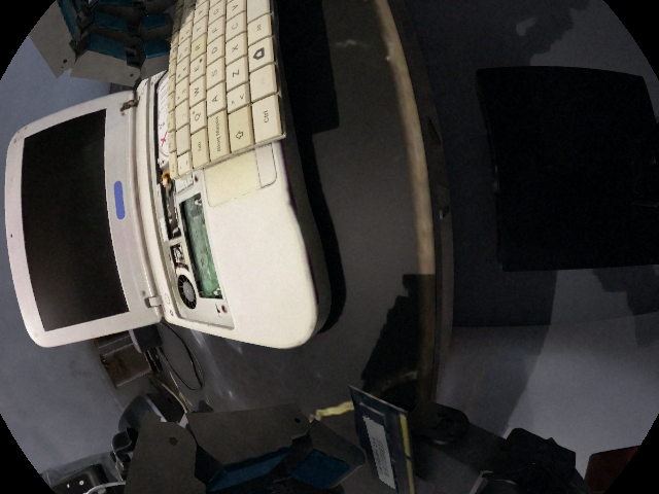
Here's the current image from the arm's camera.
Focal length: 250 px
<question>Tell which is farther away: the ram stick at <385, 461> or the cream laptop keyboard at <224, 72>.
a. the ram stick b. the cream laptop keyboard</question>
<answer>b. the cream laptop keyboard</answer>
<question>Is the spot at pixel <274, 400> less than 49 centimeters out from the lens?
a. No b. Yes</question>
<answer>b. Yes</answer>
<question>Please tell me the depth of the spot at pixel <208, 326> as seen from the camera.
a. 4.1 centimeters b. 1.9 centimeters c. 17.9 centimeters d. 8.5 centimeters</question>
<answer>c. 17.9 centimeters</answer>
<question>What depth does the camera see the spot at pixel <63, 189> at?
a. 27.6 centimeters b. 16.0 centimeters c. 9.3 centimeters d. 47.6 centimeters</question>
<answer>b. 16.0 centimeters</answer>
